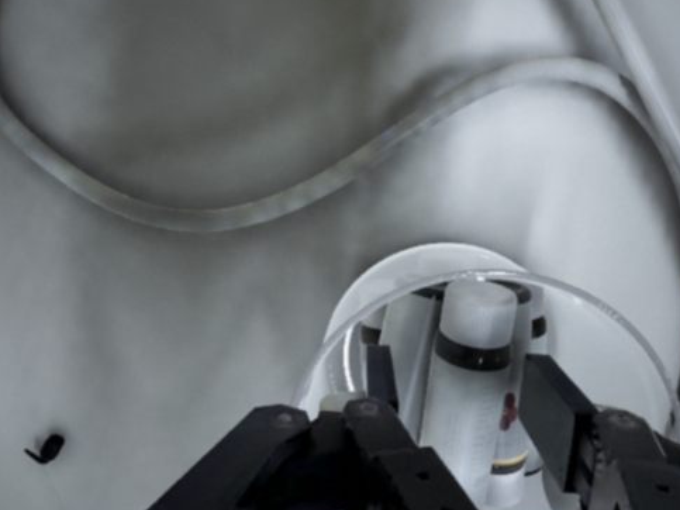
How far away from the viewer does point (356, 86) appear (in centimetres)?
20.2

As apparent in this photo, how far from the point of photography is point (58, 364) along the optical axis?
23.4cm

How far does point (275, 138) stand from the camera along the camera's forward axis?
0.208 metres

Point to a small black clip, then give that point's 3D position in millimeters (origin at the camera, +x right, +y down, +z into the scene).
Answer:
[44, 458], at (-132, 91, 238)

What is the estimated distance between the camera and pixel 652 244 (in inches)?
8.34

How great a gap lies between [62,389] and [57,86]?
0.130 metres

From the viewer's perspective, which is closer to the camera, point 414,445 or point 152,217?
point 414,445

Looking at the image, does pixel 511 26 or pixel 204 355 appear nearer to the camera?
pixel 511 26

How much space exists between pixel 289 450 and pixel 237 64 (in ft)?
0.493

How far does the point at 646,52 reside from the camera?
6.65 inches

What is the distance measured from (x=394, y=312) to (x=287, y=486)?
0.077 metres

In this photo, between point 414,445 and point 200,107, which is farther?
point 200,107

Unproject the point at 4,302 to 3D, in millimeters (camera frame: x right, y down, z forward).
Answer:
(-144, 20, 228)

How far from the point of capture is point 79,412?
239mm

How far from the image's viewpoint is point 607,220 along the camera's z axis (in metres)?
0.210

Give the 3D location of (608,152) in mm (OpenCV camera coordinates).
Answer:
(103, -39, 204)

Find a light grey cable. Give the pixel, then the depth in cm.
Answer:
(644, 96), 17.4 cm

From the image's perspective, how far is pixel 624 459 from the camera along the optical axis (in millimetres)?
95
